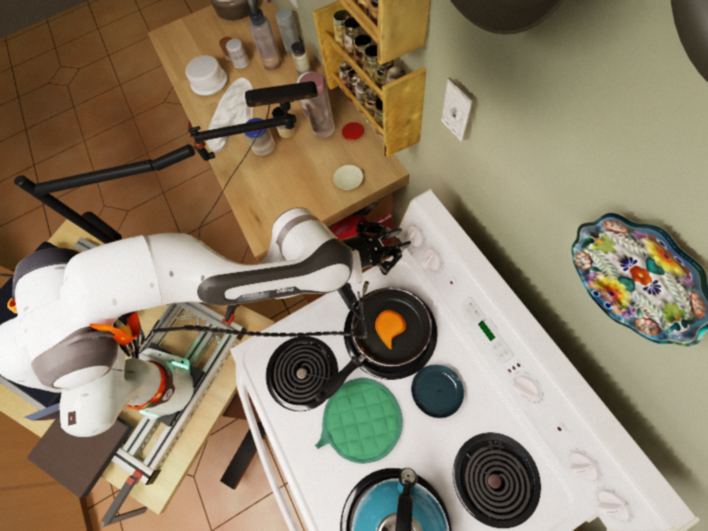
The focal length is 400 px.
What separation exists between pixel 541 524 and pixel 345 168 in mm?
1057

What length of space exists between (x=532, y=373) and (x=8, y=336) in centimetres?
89.9

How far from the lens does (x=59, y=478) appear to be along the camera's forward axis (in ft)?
3.565

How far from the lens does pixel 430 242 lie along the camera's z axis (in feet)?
3.038

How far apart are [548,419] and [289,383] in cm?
61.8

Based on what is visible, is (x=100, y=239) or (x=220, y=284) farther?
(x=100, y=239)

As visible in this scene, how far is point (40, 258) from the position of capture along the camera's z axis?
594 millimetres

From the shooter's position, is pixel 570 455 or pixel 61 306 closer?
pixel 61 306

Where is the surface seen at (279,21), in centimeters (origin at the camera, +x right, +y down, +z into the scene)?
(-26.2, -85.9, 140.7)

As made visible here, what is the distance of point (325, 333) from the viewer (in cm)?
96.0

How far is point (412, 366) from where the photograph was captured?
103.2 centimetres

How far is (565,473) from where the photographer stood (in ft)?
2.932

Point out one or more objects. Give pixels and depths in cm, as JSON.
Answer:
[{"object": "black frying pan", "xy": [415, 308], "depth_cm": 106.6}, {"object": "bottle", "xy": [257, 26], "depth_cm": 134.9}, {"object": "green pot holder", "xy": [375, 429], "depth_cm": 96.6}, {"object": "oven door", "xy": [268, 466], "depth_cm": 102.6}, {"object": "blue kettle", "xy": [400, 498], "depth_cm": 77.2}, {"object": "coil stove burner", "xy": [497, 480], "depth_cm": 89.8}]

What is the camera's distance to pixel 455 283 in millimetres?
897

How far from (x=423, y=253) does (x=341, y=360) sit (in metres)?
0.353

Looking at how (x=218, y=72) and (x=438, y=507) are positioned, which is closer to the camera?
(x=438, y=507)

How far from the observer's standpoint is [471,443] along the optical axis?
0.936m

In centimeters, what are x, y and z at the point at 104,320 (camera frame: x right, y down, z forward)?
(-36.2, 8.0, 58.0)
